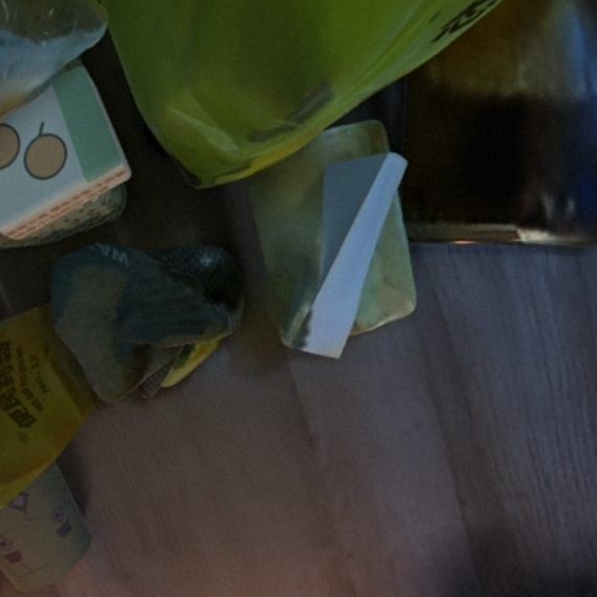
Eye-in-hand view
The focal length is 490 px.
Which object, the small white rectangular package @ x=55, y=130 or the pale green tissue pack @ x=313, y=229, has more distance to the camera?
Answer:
The pale green tissue pack is further away.
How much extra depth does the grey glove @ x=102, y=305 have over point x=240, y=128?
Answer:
My estimate is 0.108m.
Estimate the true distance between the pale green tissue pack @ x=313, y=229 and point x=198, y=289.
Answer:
Close to 0.080m.
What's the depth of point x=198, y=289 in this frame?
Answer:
I'd estimate 0.299m.
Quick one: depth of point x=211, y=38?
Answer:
I'd say 0.165m.
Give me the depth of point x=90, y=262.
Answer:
Point x=90, y=262 sits about 0.295m away.
